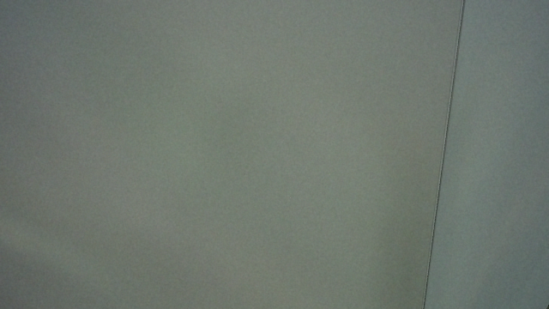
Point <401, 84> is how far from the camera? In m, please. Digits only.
1.38
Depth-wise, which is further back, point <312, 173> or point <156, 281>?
point <156, 281>
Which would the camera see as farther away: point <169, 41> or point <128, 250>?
point <128, 250>
